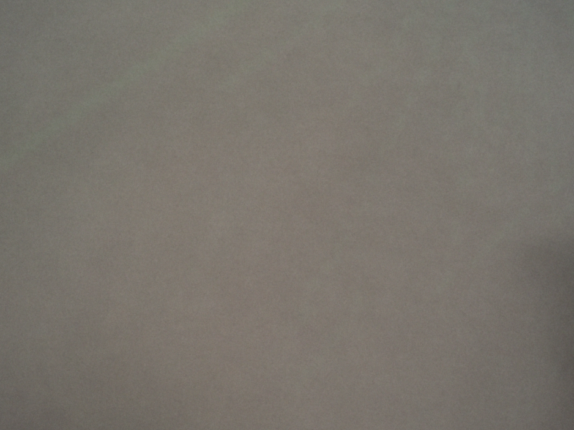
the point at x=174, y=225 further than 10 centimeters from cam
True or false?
true

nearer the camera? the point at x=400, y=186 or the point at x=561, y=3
That would be the point at x=400, y=186.

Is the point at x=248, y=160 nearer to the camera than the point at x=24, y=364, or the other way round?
It looks like the point at x=24, y=364 is nearer.

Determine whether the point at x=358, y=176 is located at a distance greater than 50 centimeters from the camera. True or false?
false

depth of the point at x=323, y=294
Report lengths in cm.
20.4 centimeters, roughly.

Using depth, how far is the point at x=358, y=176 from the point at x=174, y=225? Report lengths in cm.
That's roughly 5.4 centimeters.

